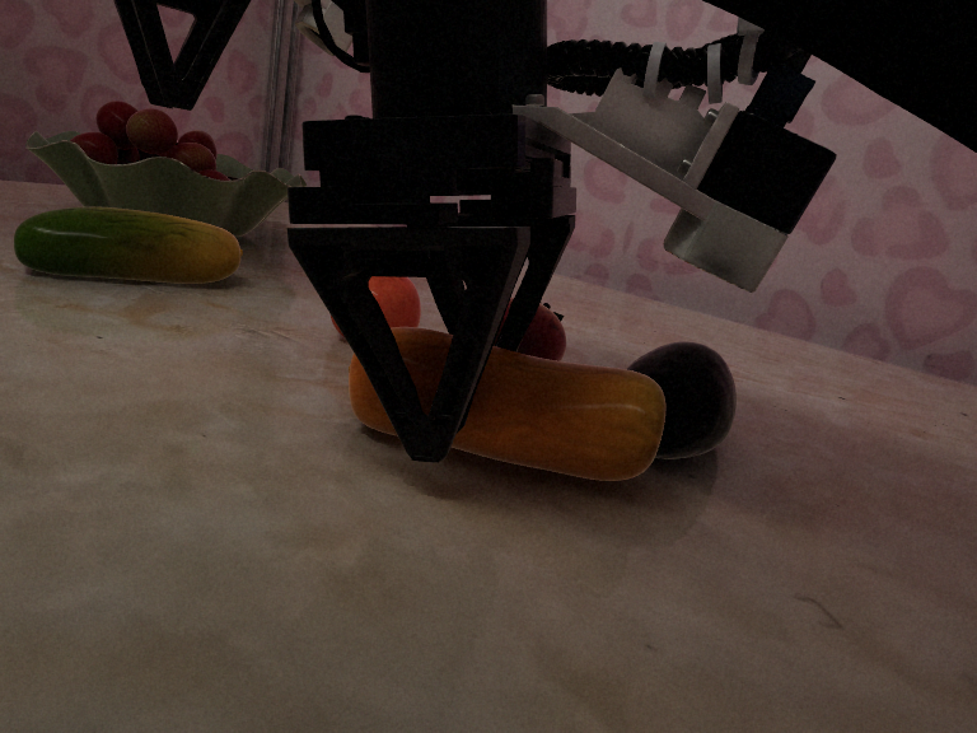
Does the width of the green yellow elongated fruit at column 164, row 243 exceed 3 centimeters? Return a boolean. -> true
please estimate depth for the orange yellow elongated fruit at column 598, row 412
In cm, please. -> 23.7
